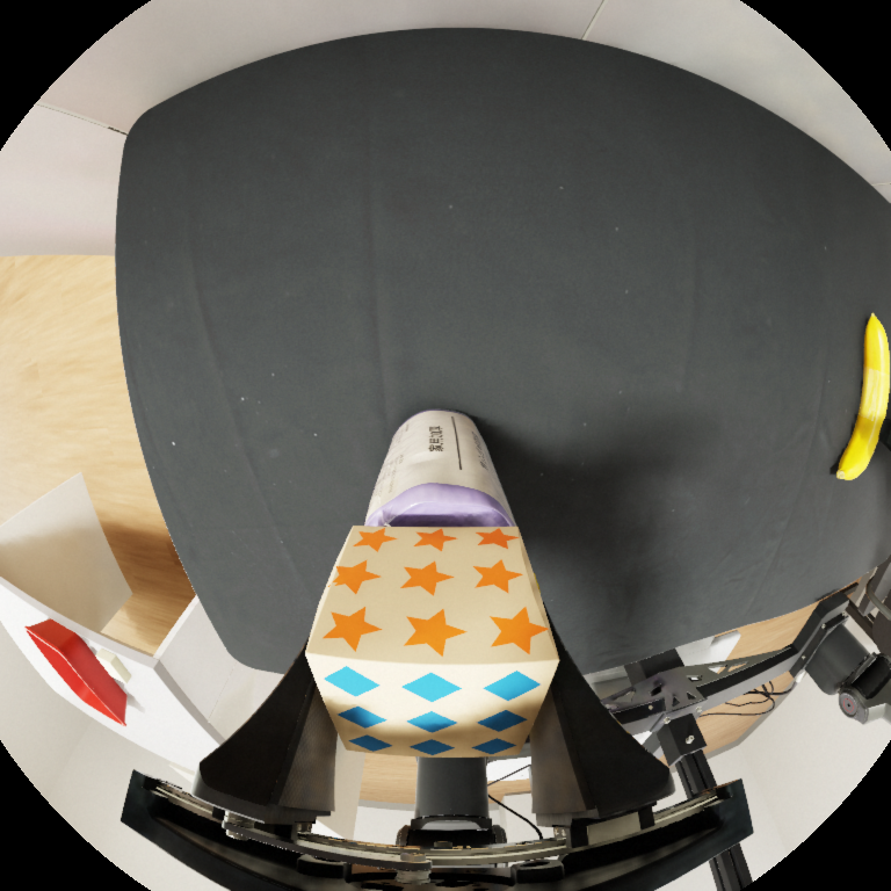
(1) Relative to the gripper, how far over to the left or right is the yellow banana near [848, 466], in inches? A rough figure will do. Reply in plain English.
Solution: Centering the tool tip on the yellow banana near [848, 466] calls for a sideways translation of 17 in right.
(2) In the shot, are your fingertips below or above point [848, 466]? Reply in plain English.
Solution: In the shot, the fingertips are below point [848, 466].
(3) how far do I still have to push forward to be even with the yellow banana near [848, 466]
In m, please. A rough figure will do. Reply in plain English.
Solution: In the pointing direction, the distance still to close between the jaws and the yellow banana near [848, 466] is 0.11 m.
